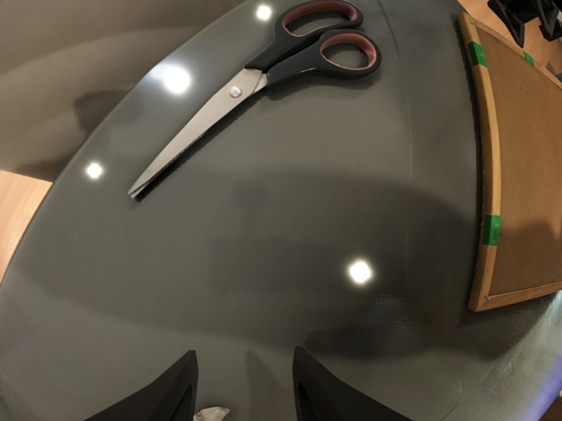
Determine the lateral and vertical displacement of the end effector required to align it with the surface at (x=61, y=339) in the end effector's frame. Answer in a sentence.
To line the gripper up with the surface at (x=61, y=339) in its own frame, it should move 16.3 centimeters to the left and 5.9 centimeters down.
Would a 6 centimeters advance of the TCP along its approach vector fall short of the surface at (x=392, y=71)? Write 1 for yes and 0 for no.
1
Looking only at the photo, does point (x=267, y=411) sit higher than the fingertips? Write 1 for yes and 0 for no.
0.
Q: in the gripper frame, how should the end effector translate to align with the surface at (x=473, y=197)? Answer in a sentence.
Move 18.7 centimeters to the right and 6.2 centimeters up to align with the surface at (x=473, y=197).
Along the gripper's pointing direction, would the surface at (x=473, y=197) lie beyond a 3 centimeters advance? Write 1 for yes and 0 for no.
1
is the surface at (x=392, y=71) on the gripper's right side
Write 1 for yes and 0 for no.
1
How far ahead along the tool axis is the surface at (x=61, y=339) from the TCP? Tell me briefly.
About 6.1 centimeters, forward only.
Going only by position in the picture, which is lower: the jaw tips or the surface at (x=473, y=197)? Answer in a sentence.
The jaw tips are lower in the picture.
